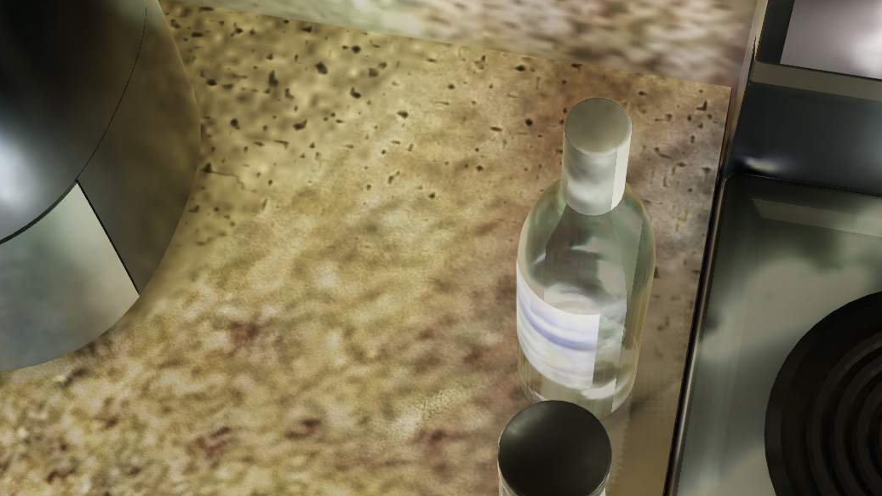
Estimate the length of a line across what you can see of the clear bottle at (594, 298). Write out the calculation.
Physical size ≈ 6.6 cm
Endpoints: (516, 294), (648, 302)
Size in pixels = √((648 − 516)² + (302 − 294)²) = 132 px
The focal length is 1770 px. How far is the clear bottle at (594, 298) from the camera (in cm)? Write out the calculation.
Distance from the camera = focal length × physical size / size in pixels = 1770 × 6.6 / 132 = 88.5 cm
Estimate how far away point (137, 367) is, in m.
1.044
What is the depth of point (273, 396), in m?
1.034
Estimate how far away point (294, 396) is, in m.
1.034
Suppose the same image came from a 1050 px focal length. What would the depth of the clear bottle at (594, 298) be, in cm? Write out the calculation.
Distance from the camera = focal length × physical size / size in pixels = 1050 × 6.6 / 132 = 52.5 cm
